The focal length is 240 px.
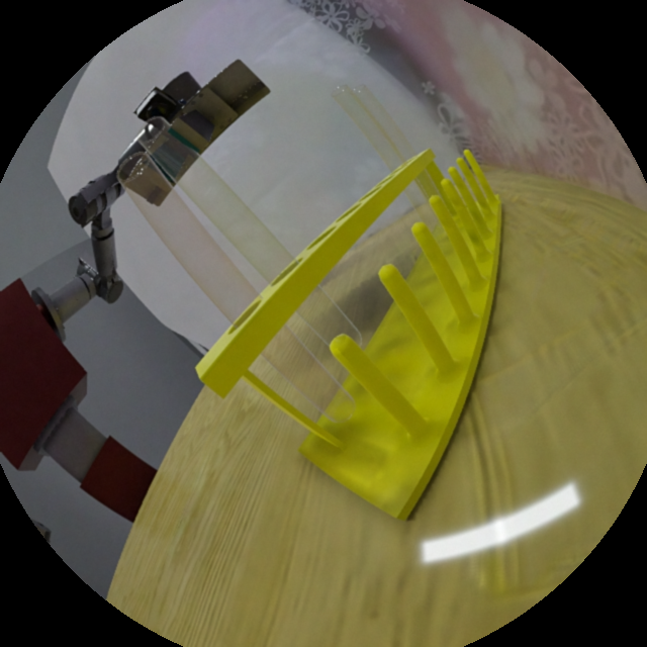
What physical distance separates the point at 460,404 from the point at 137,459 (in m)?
0.549

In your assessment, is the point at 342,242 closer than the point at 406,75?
Yes

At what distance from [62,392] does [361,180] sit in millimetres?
685

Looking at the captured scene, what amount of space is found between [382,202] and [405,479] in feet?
0.498

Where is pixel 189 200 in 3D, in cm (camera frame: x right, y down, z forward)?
(-27.8, -25.5, 40.6)

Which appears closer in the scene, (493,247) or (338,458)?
(338,458)

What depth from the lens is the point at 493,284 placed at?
12.8cm

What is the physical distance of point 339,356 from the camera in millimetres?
68

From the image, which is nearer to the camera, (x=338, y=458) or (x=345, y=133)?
(x=338, y=458)

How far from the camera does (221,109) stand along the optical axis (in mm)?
121

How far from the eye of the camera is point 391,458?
9.2cm

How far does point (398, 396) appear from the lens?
7.7cm

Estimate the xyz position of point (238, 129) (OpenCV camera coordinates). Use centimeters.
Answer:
(-15.9, -35.9, 33.1)

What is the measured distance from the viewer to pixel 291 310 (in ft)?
0.331

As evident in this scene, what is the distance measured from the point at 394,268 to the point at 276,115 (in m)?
0.434

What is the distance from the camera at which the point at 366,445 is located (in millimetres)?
107

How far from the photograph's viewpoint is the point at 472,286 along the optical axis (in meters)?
0.129
